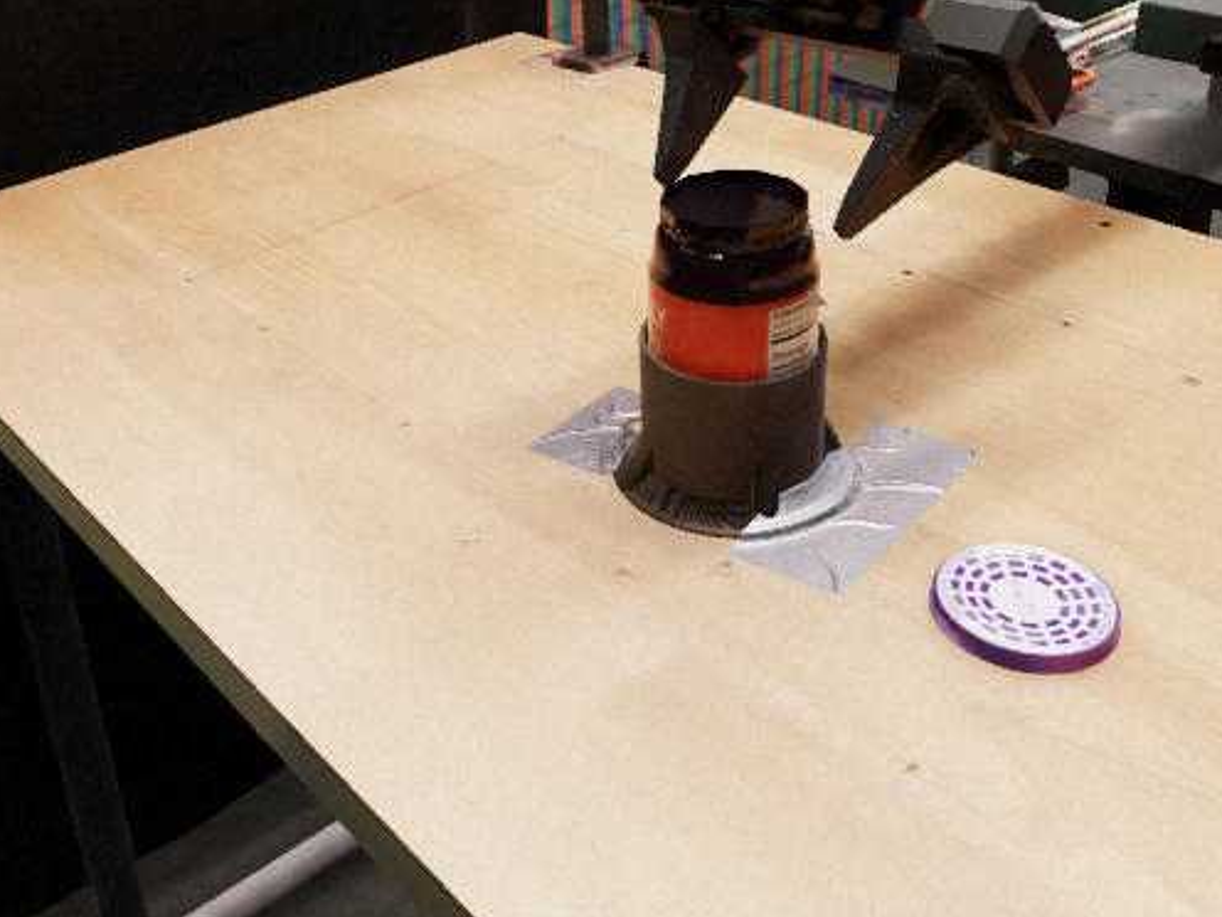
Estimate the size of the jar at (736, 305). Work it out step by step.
True size ≈ 9.2 cm
Edge pixels: (736, 170), (736, 381)
Size in pixels = 381 − 170 = 211 px
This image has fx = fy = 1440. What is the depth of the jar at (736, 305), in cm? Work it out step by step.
Distance from the camera = focal length × true size / size in pixels = 1440 × 9.2 / 211 = 62.8 cm
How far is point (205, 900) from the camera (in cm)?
150.9
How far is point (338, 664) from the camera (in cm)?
55.3
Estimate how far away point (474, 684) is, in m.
0.537
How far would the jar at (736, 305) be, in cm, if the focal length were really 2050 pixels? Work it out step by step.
Distance from the camera = focal length × true size / size in pixels = 2050 × 9.2 / 211 = 89.4 cm
